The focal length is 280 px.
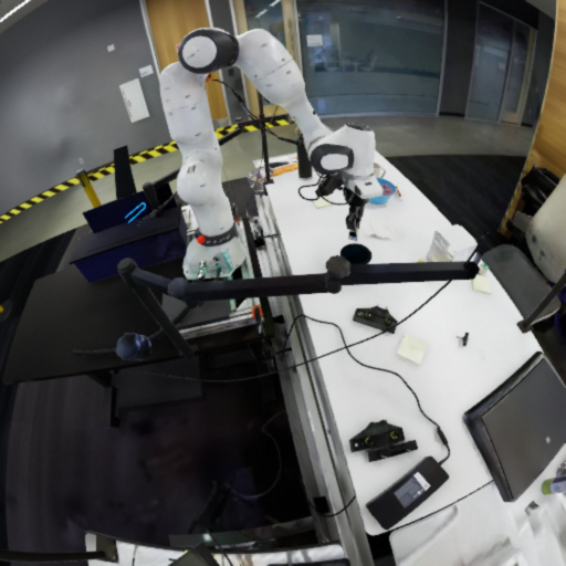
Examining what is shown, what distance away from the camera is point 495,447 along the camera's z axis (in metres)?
0.48

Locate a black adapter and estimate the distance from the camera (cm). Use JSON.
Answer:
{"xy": [402, 495], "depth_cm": 46.3}

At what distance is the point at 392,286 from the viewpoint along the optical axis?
0.89 metres

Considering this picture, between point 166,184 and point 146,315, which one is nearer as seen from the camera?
point 146,315

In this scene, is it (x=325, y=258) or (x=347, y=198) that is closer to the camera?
(x=347, y=198)

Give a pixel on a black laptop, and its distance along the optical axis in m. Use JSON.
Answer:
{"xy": [506, 446], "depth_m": 0.473}

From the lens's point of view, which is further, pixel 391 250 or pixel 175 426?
pixel 175 426

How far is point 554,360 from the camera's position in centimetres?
126.5

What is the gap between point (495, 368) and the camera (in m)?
0.65

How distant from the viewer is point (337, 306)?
0.86 m

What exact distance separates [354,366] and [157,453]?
125.4cm

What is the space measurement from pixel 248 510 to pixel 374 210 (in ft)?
5.06

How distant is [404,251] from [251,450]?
1.19 metres

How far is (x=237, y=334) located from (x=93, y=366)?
0.52 metres

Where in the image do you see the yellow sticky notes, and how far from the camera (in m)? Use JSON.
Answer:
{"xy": [407, 352], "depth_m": 0.721}

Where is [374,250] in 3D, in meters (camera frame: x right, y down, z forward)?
(0.341, -0.122, 1.008)

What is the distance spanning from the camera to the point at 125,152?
32.01 inches

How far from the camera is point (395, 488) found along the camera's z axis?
0.48 metres

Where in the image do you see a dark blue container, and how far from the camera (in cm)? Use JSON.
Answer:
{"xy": [157, 240], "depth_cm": 95.6}

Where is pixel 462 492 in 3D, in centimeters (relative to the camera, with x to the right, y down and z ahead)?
(44.1, 51.5, 45.1)

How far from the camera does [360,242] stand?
104.1cm
